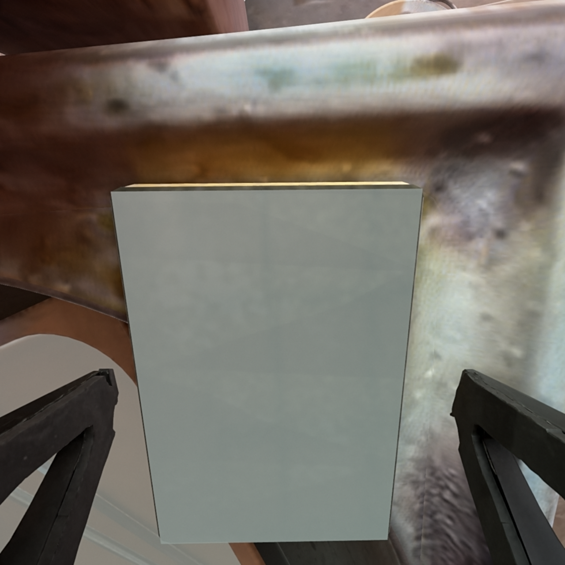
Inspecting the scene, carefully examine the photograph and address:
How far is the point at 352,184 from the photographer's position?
94 mm

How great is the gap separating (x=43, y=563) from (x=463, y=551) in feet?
0.492

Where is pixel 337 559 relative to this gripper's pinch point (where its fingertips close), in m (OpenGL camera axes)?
(0.042, -0.186, -0.184)

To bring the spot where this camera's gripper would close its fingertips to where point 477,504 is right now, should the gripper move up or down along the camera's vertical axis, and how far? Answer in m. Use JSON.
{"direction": "down", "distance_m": 0.023}

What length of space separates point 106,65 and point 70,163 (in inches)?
1.14

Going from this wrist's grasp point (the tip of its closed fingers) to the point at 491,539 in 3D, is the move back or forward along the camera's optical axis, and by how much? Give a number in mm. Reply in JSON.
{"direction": "back", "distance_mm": 18}

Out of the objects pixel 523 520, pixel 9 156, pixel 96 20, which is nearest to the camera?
pixel 523 520

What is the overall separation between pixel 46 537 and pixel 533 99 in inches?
5.71

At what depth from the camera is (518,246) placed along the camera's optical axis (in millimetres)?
104

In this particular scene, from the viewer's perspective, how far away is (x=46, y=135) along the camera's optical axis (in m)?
0.092

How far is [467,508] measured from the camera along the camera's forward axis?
13.8 centimetres

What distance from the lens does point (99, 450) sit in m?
0.088

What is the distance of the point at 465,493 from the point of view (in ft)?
0.449

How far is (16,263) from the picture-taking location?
11.6 cm

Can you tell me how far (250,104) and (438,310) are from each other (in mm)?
88

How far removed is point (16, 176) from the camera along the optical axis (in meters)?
0.103

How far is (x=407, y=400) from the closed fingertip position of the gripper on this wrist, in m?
0.061

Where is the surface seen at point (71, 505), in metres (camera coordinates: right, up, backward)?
(-0.045, -0.048, -0.077)

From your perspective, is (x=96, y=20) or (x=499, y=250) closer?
(x=499, y=250)

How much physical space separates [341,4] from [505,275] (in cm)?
106.2

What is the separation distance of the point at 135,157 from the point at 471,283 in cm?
10.8

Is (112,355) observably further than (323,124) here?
Yes

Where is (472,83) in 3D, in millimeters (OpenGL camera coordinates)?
(44, 46, -84)

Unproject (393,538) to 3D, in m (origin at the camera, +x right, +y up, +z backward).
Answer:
(0.047, -0.109, -0.154)

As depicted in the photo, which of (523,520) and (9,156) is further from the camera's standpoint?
(9,156)

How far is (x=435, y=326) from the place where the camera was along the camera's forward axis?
12.5 centimetres

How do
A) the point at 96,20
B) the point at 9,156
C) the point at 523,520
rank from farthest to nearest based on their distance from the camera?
the point at 96,20 → the point at 9,156 → the point at 523,520
